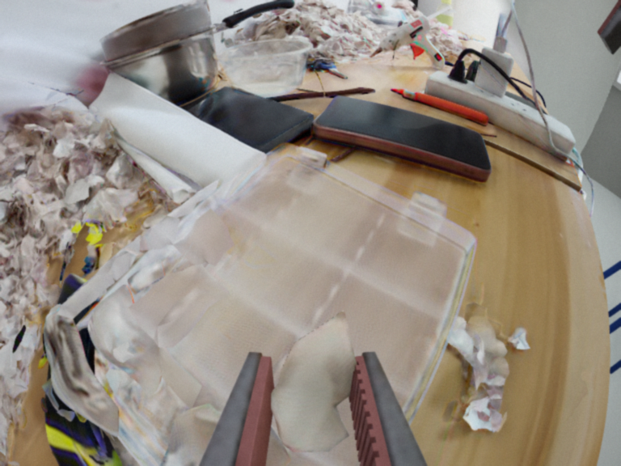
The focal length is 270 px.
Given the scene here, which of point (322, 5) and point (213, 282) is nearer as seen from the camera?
point (213, 282)

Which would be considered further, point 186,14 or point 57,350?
point 186,14

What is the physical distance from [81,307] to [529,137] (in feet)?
1.360

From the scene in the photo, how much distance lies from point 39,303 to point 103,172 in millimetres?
131

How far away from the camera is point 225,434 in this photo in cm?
4.7

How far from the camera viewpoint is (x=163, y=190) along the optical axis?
170mm

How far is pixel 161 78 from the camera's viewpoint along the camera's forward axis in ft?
0.816

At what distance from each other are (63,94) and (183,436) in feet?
1.038

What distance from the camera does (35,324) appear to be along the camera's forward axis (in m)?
0.111

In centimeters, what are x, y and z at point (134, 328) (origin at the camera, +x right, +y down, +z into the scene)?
(-8.1, 4.4, 10.4)

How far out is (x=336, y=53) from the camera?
0.422 meters

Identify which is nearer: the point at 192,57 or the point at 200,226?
the point at 200,226

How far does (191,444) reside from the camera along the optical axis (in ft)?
0.248

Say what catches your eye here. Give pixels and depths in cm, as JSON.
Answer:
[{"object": "black phone", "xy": [387, 124], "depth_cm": 22.5}, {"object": "steel pot", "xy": [192, 20], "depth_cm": 22.5}, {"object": "long white packaging", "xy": [171, 141], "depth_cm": 18.9}, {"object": "white petal", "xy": [311, 379], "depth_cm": 7.6}]

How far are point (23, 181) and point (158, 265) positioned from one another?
16.5cm

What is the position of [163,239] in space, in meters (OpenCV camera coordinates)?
(-0.080, 0.003, 0.135)

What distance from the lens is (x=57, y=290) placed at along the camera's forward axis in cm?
13.2

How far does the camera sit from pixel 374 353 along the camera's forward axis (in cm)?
7.7
